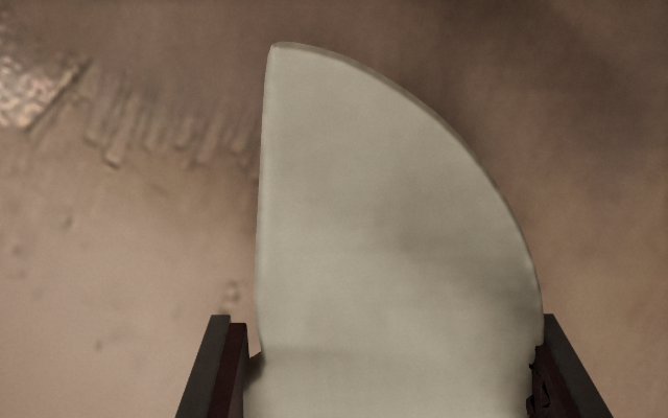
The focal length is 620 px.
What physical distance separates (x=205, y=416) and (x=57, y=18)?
0.10 metres

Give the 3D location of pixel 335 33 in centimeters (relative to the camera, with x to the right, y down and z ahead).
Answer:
(0.0, -4.0, 14.2)

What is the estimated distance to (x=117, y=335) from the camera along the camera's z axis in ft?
0.53

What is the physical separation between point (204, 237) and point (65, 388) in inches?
2.24

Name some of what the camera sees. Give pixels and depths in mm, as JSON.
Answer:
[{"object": "cream half disc", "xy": [368, 283], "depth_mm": 102}]

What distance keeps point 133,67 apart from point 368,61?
54mm

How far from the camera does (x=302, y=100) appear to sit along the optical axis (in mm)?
96

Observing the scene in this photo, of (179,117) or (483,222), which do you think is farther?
(179,117)

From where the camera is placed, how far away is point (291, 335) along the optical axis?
0.10 metres

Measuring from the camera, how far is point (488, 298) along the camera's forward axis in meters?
0.10

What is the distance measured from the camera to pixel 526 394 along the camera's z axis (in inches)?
4.18

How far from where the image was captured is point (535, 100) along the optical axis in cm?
14.6

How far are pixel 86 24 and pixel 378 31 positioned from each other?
0.218 feet

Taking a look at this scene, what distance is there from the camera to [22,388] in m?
0.16

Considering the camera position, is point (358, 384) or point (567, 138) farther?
point (567, 138)

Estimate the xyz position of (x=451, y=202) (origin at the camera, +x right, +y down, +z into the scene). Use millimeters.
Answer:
(19, -1, 100)

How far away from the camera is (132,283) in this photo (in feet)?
0.51
